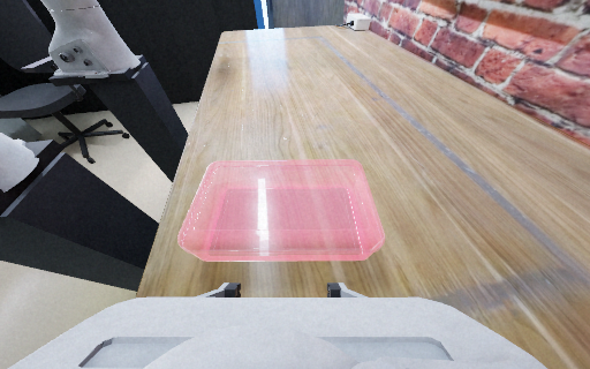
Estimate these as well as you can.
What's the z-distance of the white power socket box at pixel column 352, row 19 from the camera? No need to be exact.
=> Roughly 36 inches.
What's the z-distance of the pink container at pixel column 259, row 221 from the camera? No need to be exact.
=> Roughly 7 inches.
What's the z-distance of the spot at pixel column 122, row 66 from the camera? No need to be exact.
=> Roughly 22 inches.
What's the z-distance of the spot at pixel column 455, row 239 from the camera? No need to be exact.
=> Roughly 9 inches.
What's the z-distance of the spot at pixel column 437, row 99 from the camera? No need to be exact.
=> Roughly 18 inches.
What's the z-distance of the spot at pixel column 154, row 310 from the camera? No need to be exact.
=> Roughly 4 inches.
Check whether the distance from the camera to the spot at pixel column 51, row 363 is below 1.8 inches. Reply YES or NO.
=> NO
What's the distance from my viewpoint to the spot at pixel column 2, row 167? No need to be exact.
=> About 10 inches.
